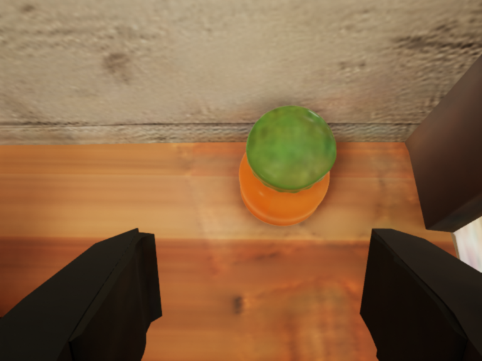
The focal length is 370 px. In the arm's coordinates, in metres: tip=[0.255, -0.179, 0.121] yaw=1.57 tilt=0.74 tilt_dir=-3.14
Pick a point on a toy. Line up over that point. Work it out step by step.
Toy: at (273, 169)
Where the gripper would land: (251, 290)
Offset right in the image ≈ 0.007 m
Offset up in the image ≈ 0.035 m
Image right, in the arm's axes = (cos(yaw), sin(yaw)) = (cos(1.57), sin(1.57)) = (0.001, 1.000)
Image up, in the arm's axes = (-sin(yaw), cos(yaw)) = (-1.000, 0.001)
Move = offset right × image right + offset up × image up = 0.007 × (0.001, 1.000) + 0.035 × (-1.000, 0.001) = (-0.035, 0.007) m
New position = tip + move = (0.255, -0.179) + (-0.035, 0.007) = (0.220, -0.172) m
Distance to move = √((-0.035)² + 0.007²) = 0.036 m
Lined up already (within 0.02 m)? 0.036 ≥ 0.02, so no
